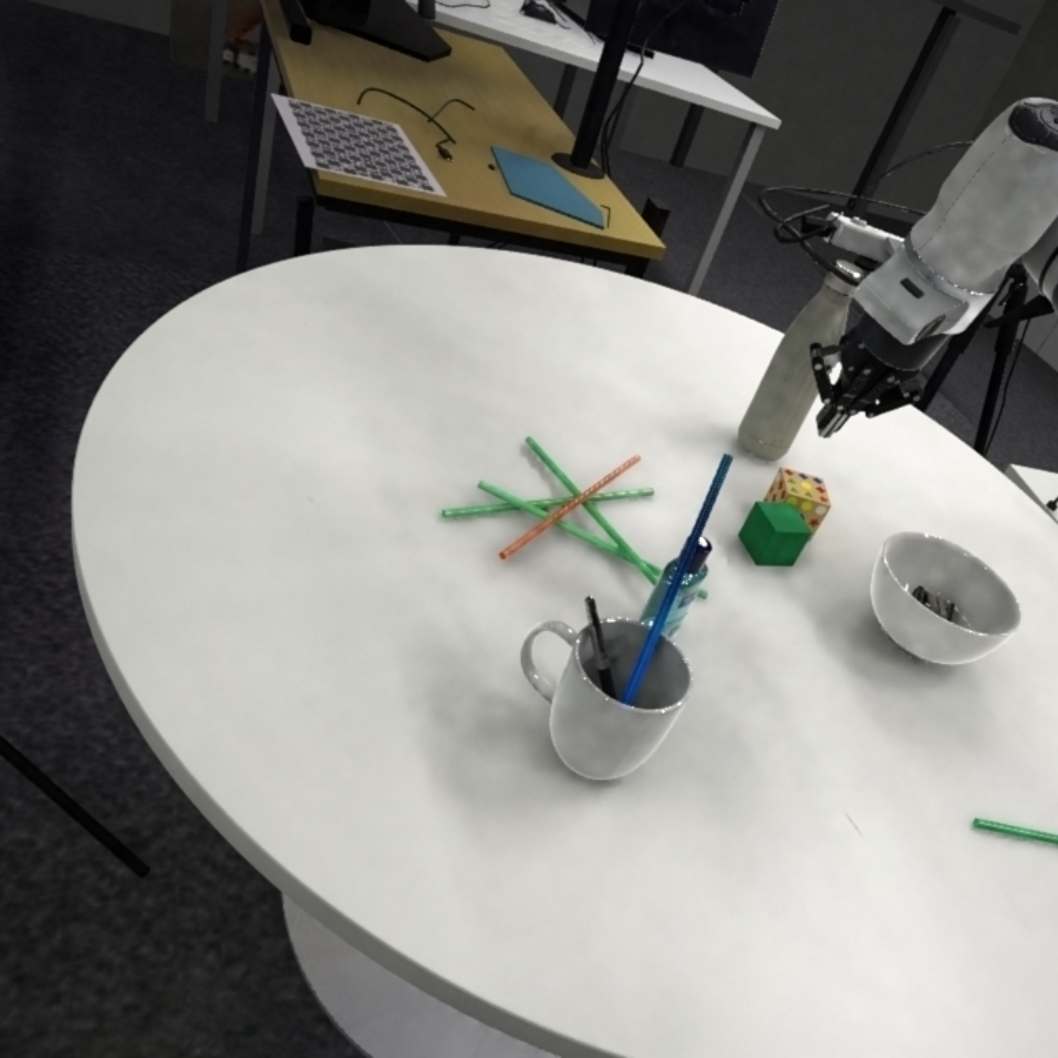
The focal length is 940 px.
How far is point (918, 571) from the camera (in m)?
1.023
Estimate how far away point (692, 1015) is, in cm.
58.8
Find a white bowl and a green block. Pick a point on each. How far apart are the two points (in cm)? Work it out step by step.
White bowl: pixel (980, 590), depth ≈ 100.2 cm
Green block: pixel (762, 535), depth ≈ 98.5 cm
Offset in the image plane ≈ 24.1 cm
Depth offset = 100.2 − 98.5 = 1.7 cm
Straight-line distance = √(offset in the image plane² + depth offset²) = √(24.1² + 1.7²) = 24.2 cm
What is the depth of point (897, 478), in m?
1.272
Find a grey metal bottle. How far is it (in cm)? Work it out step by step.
Location: (774, 434)
Edge pixels: (755, 457), (835, 290)
Size in the image = √((835 − 755)² + (457 − 290)²) = 185 px
Real size ≈ 22.2 cm
Distance = focal length × real size / size in the image = 940 × 22.2 / 185 = 112.8 cm
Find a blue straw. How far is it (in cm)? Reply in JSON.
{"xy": [701, 521], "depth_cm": 70.7}
